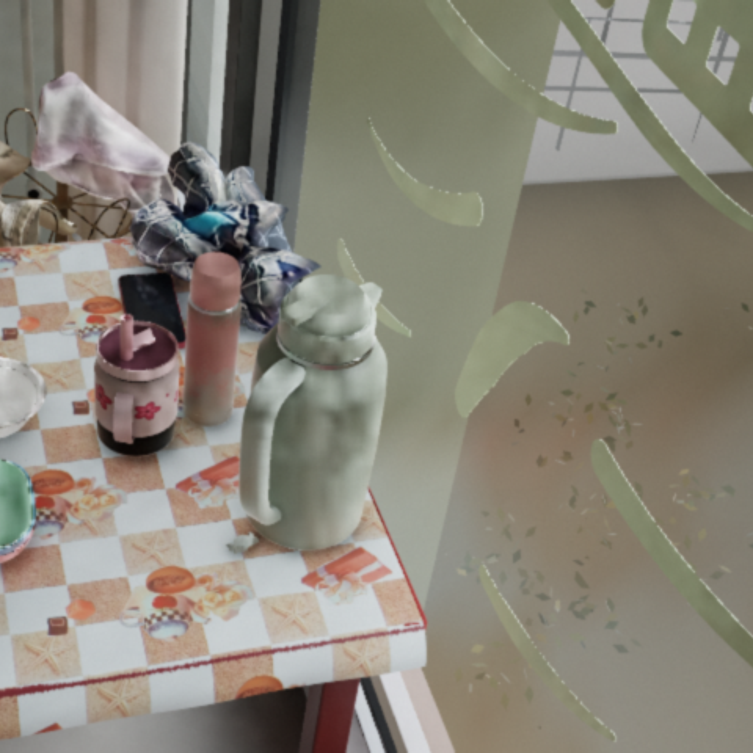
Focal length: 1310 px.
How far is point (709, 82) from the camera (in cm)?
89.7
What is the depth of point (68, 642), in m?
1.397
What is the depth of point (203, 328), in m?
1.586
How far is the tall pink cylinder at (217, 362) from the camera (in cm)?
164.4
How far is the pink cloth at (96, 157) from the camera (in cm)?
225.0
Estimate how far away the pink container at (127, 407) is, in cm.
158.2
